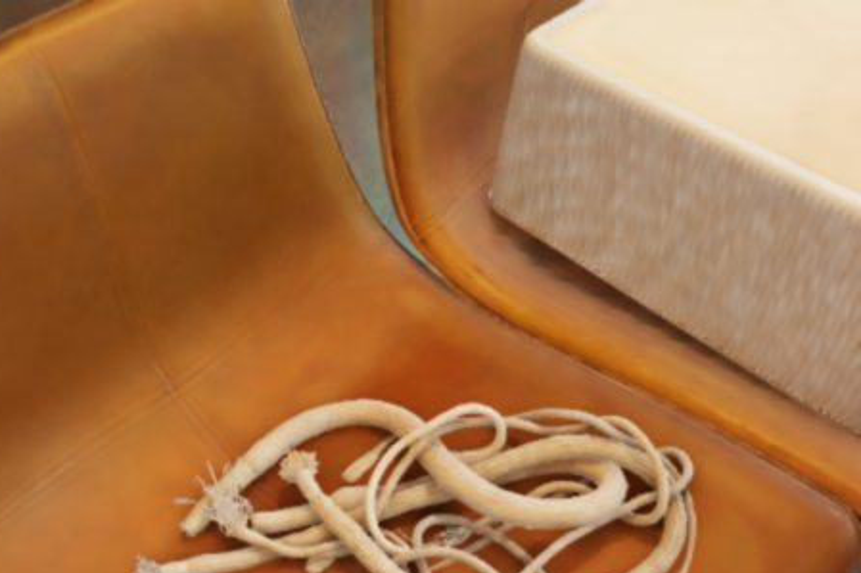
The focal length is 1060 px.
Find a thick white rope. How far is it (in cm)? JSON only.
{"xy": [453, 476], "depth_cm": 66.7}
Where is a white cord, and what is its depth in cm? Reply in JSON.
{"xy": [384, 462], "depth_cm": 68.4}
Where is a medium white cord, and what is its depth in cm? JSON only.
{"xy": [223, 512], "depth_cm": 68.9}
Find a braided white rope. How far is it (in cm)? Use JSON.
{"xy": [334, 527], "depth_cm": 67.2}
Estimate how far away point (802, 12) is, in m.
0.79
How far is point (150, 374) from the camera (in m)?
0.73
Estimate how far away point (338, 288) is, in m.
0.80
